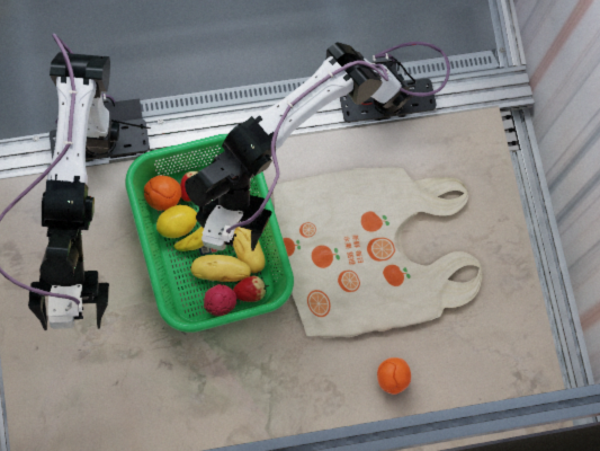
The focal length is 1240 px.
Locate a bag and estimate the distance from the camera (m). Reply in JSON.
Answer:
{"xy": [363, 220], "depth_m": 2.539}

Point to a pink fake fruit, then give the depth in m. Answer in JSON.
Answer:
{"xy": [214, 298], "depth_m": 2.435}

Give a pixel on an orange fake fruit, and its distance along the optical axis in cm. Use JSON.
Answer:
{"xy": [396, 377], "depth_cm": 241.2}

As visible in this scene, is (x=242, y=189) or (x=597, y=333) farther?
(x=597, y=333)

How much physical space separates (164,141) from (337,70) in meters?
0.555

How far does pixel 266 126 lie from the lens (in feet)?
7.056

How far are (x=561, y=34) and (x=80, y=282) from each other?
3.486 ft

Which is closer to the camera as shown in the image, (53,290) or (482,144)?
(53,290)

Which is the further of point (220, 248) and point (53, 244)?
point (220, 248)

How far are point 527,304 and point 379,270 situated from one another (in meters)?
0.313

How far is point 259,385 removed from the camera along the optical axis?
2.457 m

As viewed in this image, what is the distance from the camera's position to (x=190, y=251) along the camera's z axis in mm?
2524

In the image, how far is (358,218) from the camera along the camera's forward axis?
8.335ft

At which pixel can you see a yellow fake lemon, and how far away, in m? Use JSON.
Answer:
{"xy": [171, 223], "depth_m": 2.473}

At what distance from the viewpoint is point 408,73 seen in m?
2.555

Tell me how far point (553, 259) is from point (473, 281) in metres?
0.208

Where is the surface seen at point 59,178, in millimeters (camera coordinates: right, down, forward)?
(-405, -79, 2086)

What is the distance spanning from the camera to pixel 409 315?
2496 mm

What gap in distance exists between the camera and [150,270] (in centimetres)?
240.3

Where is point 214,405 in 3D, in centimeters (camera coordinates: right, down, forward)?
(-16.8, 35.3, 244.0)

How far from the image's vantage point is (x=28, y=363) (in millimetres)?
2439

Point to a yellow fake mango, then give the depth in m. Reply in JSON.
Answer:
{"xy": [206, 265], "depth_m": 2.469}

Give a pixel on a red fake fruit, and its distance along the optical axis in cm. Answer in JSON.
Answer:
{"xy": [257, 288], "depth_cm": 245.5}
